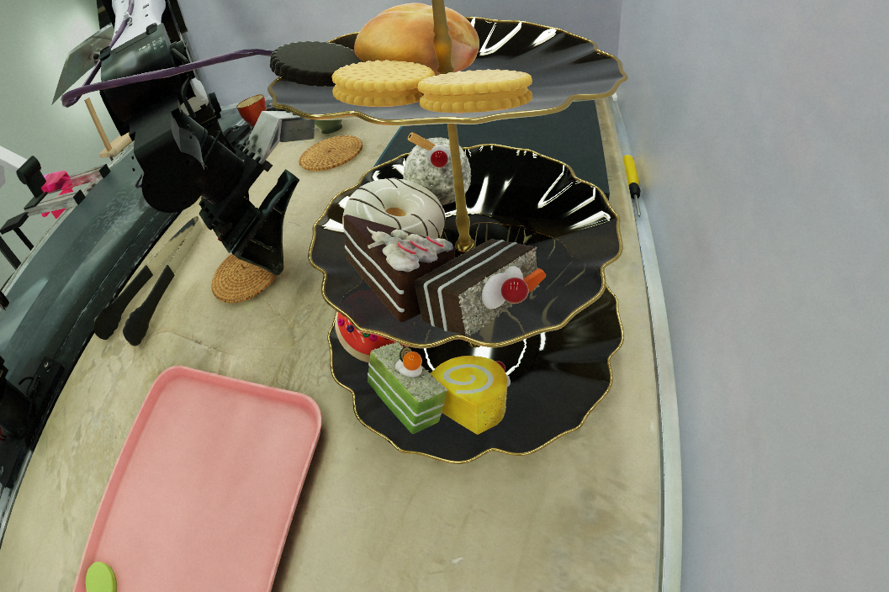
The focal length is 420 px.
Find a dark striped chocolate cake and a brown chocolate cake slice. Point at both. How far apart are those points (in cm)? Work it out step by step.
Dark striped chocolate cake: pixel (498, 278), depth ≈ 20.9 cm
Brown chocolate cake slice: pixel (402, 256), depth ≈ 20.9 cm
Gap in the image plane ≈ 5.0 cm
Depth gap = 20.9 - 20.9 = 0.0 cm
Straight-line distance = √(gap in the image plane² + depth gap²) = √(5.0² + 0.0²) = 5.0 cm
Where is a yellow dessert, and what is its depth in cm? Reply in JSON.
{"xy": [470, 395], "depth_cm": 29.0}
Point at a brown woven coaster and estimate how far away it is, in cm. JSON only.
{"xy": [314, 159], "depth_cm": 61.3}
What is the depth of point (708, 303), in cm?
29.1
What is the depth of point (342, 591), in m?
0.25
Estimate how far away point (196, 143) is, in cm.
28.7
